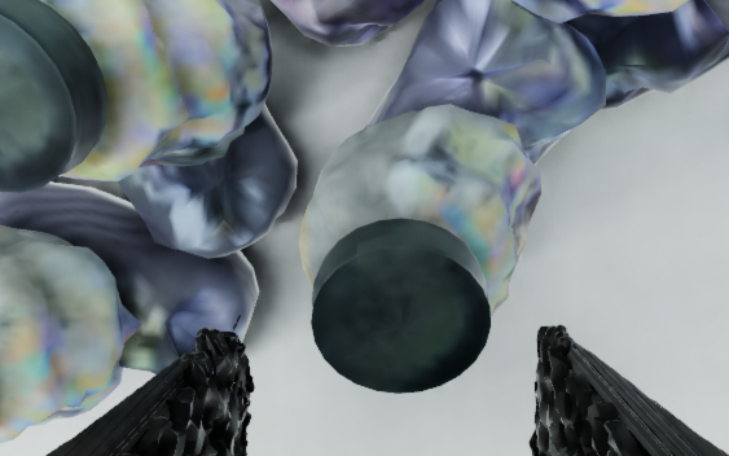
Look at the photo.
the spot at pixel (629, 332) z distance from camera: 17.1 cm
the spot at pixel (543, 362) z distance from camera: 9.0 cm
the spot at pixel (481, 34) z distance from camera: 12.5 cm
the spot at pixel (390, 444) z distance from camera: 18.5 cm
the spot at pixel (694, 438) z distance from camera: 6.2 cm
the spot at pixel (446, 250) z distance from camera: 9.8 cm
